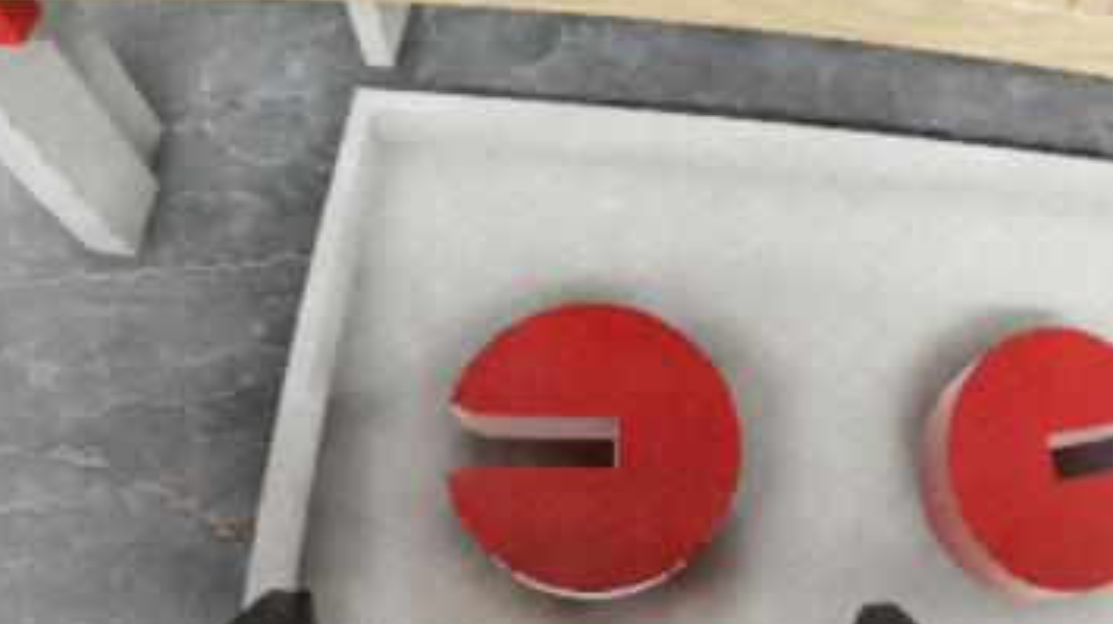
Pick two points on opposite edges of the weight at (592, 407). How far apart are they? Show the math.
Actual size ≈ 4.4 cm
Edge pixels: (592, 304), (592, 598)
Size in the image = 598 − 304 = 294 px
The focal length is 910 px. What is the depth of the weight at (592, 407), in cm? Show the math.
Depth = focal length × actual size ÷ size in the image = 910 × 4.4 ÷ 294 = 13.6 cm
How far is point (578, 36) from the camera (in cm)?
20.2
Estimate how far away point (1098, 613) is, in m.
0.130
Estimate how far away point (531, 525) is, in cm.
12.4
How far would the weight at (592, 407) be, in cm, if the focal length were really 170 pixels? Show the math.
Depth = focal length × actual size ÷ size in the image = 170 × 4.4 ÷ 294 = 2.5 cm
